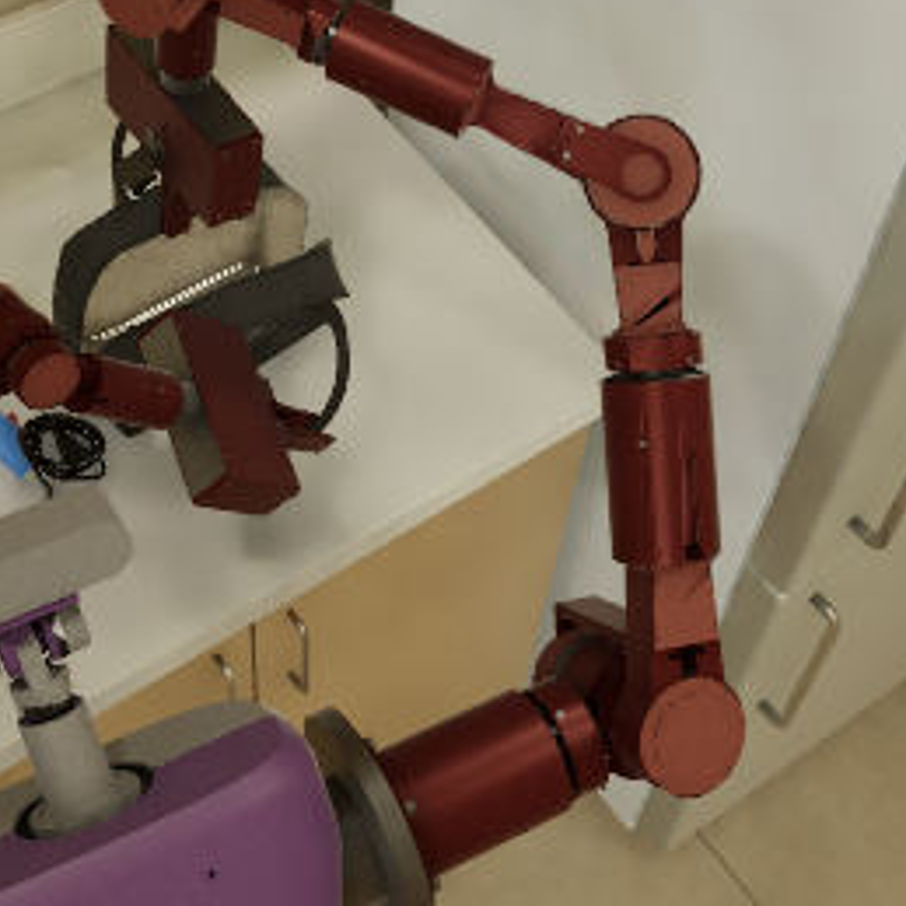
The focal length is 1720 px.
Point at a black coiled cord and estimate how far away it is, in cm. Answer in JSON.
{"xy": [33, 439], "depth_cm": 151.8}
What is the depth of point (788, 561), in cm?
164.4
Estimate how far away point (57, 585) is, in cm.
102.5
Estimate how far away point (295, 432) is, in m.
1.440
